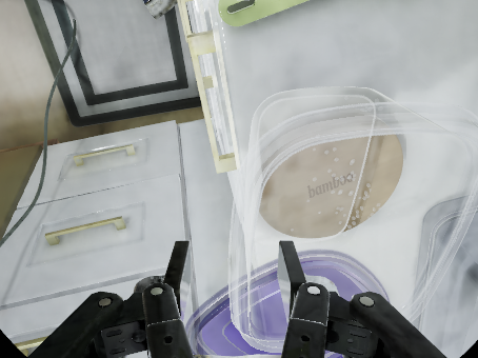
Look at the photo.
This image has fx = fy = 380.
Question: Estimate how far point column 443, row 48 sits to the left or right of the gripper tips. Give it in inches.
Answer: right: 4.7

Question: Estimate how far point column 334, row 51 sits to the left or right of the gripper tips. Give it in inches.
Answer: right: 2.2

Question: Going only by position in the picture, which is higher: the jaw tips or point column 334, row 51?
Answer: point column 334, row 51

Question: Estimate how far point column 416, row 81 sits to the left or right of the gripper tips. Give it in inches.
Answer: right: 4.3

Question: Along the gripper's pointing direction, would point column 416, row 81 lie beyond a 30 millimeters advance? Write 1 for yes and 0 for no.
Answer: 1

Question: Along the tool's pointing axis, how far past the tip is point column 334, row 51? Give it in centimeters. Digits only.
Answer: 5.2

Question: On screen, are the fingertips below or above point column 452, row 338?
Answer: above

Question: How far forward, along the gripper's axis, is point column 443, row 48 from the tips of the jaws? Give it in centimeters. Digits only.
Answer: 6.3

